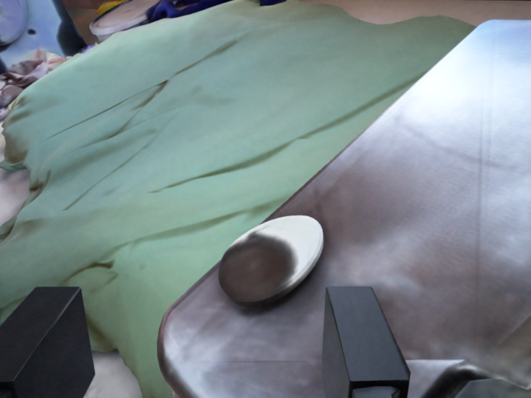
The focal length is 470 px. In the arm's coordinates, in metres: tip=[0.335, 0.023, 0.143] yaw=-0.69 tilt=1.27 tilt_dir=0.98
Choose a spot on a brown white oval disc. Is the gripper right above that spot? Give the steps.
Brown white oval disc: pixel (273, 261)
Going straight down, the gripper lands: below the picture
Error right in the picture ≈ 0.000 m
Error up in the picture ≈ 0.052 m
Picture right, in the arm's axes = (cos(yaw), sin(yaw)) = (cos(-0.69), sin(-0.69)) = (0.771, -0.637)
Picture up, in the arm's axes = (-sin(yaw), cos(yaw)) = (0.637, 0.771)
Move = error right × picture right + error up × picture up = 0.000 × (0.771, -0.637) + 0.052 × (0.637, 0.771) = (0.033, 0.040) m
Target = tip + move = (0.335, 0.023) + (0.033, 0.040) = (0.368, 0.063) m
Distance to move = √(0.033² + 0.040²) = 0.052 m
Lined up (within 0.02 m)? 0.052 ≥ 0.02, so no
